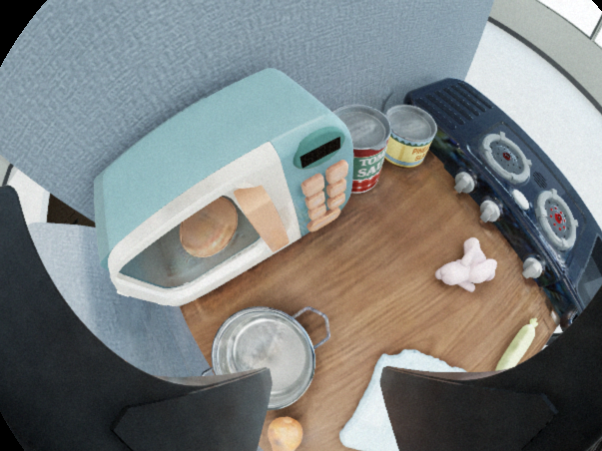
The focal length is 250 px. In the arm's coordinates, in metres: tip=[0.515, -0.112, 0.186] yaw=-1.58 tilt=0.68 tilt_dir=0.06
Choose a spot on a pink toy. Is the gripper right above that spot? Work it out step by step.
Pink toy: pixel (477, 266)
Going straight down, the gripper lands at: (329, 351)
Gap right in the image ≈ 0.159 m
Gap up in the image ≈ 0.076 m
Image right, in the arm's axes = (cos(yaw), sin(yaw)) = (cos(-1.58), sin(-1.58)) = (-0.009, -1.000)
Image up, in the arm's axes = (-sin(yaw), cos(yaw)) = (1.000, -0.009)
Move = gap right × image right + gap up × image up = 0.159 × (-0.009, -1.000) + 0.076 × (1.000, -0.009) = (0.075, -0.160) m
Goal = tip + move = (0.515, -0.112) + (0.075, -0.160) = (0.590, -0.272) m
Length of the move = √(0.075² + (-0.160)²) = 0.177 m
Lined up (within 0.02 m)? 0.177 ≥ 0.02, so no
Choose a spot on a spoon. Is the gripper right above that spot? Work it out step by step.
Spoon: pixel (506, 361)
Going straight down, the gripper lands at: (329, 351)
Gap right in the image ≈ 0.198 m
Gap up in the image ≈ -0.033 m
Image right, in the arm's axes = (cos(yaw), sin(yaw)) = (cos(-1.58), sin(-1.58)) = (-0.009, -1.000)
Image up, in the arm's axes = (-sin(yaw), cos(yaw)) = (1.000, -0.009)
Move = gap right × image right + gap up × image up = 0.198 × (-0.009, -1.000) + (-0.033) × (1.000, -0.009) = (-0.035, -0.198) m
Goal = tip + move = (0.515, -0.112) + (-0.035, -0.198) = (0.480, -0.310) m
Length of the move = √((-0.035)² + (-0.198)²) = 0.201 m
Lined up (within 0.02 m)? 0.201 ≥ 0.02, so no
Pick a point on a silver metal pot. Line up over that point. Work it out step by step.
Silver metal pot: pixel (279, 351)
Going straight down, the gripper lands at: (329, 351)
Gap right in the image ≈ -0.051 m
Gap up in the image ≈ -0.002 m
Image right, in the arm's axes = (cos(yaw), sin(yaw)) = (cos(-1.58), sin(-1.58)) = (-0.009, -1.000)
Image up, in the arm's axes = (-sin(yaw), cos(yaw)) = (1.000, -0.009)
Move = gap right × image right + gap up × image up = -0.051 × (-0.009, -1.000) + (-0.002) × (1.000, -0.009) = (-0.002, 0.051) m
Goal = tip + move = (0.515, -0.112) + (-0.002, 0.051) = (0.513, -0.061) m
Length of the move = √((-0.002)² + 0.051²) = 0.051 m
Lined up before the move (within 0.02 m)? 0.051 ≥ 0.02, so no
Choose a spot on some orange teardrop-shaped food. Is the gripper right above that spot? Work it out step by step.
Orange teardrop-shaped food: pixel (290, 433)
Going straight down, the gripper lands at: (329, 351)
Gap right in the image ≈ -0.035 m
Gap up in the image ≈ -0.080 m
Image right, in the arm's axes = (cos(yaw), sin(yaw)) = (cos(-1.58), sin(-1.58)) = (-0.009, -1.000)
Image up, in the arm's axes = (-sin(yaw), cos(yaw)) = (1.000, -0.009)
Move = gap right × image right + gap up × image up = -0.035 × (-0.009, -1.000) + (-0.080) × (1.000, -0.009) = (-0.080, 0.036) m
Goal = tip + move = (0.515, -0.112) + (-0.080, 0.036) = (0.435, -0.076) m
Length of the move = √((-0.080)² + 0.036²) = 0.088 m
Lined up (within 0.02 m)? 0.088 ≥ 0.02, so no
